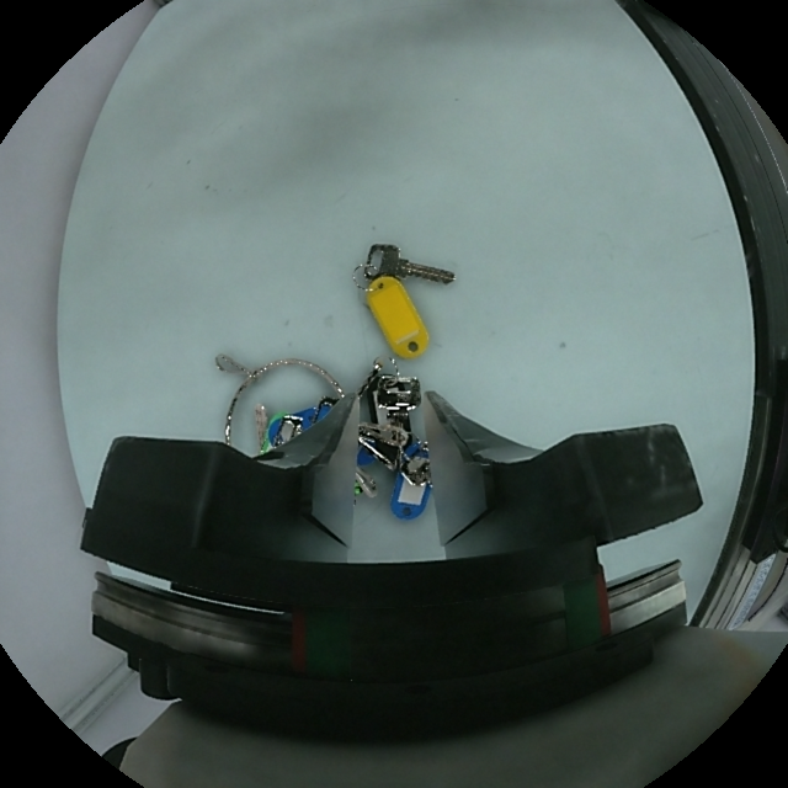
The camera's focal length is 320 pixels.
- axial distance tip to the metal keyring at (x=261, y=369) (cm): 4
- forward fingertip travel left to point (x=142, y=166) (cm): 22
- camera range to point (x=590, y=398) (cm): 17
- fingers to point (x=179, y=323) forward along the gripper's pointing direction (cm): 8
